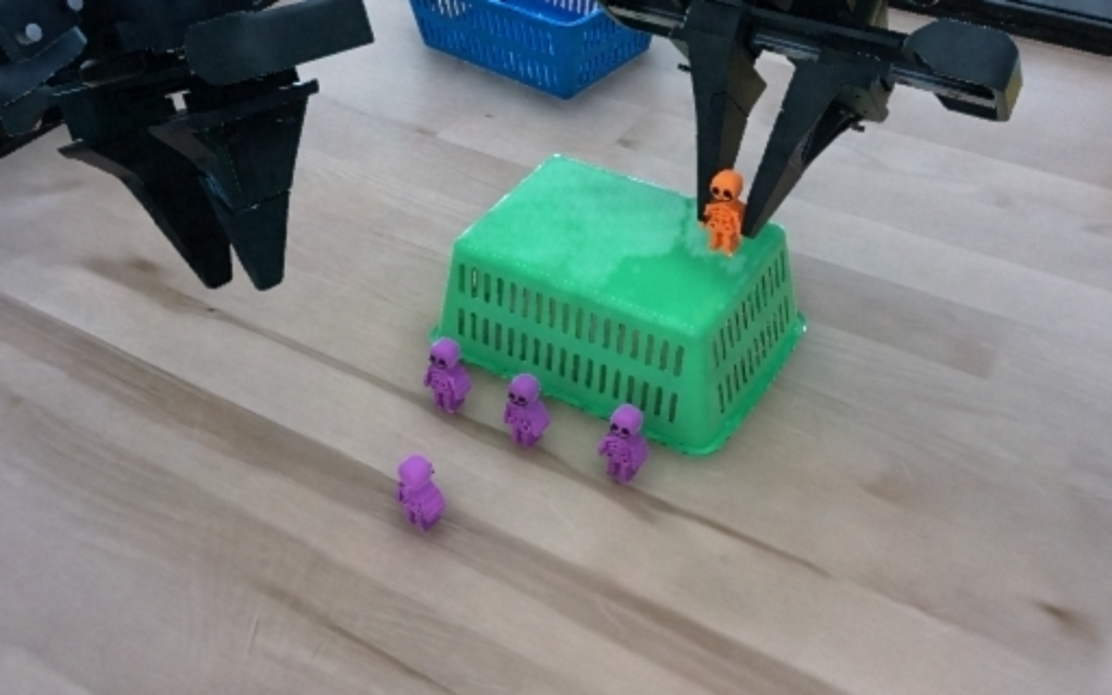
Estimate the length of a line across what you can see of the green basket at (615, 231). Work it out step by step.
True size ≈ 16.0 cm
Opposite edges: (469, 228), (786, 362)
Apparent size = √((786 - 469)² + (362 - 228)²) = 344 px
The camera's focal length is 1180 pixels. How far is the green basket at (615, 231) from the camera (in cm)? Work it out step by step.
Depth = focal length × true size / apparent size = 1180 × 16.0 / 344 = 54.9 cm
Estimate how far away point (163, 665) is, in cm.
43.7
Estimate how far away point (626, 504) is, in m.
0.491
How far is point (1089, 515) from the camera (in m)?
0.481
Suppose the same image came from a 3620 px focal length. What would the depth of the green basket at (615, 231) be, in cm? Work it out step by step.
Depth = focal length × true size / apparent size = 3620 × 16.0 / 344 = 168.4 cm
